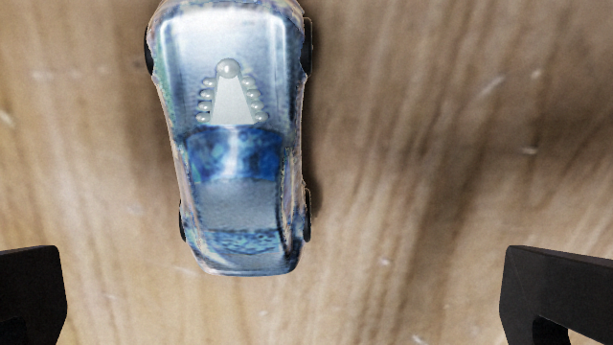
Q: how far left right up down to get on the blue grey toy car
A: 5 mm to the left, 38 mm up
Q: how far left right up down to get on the surface at (348, 307)
A: 18 mm to the right, 48 mm down
Q: how far left right up down to get on the surface at (580, 112)
A: 70 mm to the right, 21 mm up
Q: how far left right up down to get on the surface at (281, 93)
A: 1 mm to the left, 30 mm up
Q: If the end effector travels 30 mm straight along where it's pointed, does it stop short of the surface at (348, 307)? Write 1 for yes and 0 for no.
A: 1
Q: Project the fingertip-to-blue grey toy car vector onto the approach axis: how long is it?
A: 21 mm
Q: How much reach is still needed along the approach axis to get level with the surface at (281, 93)?
A: 23 mm
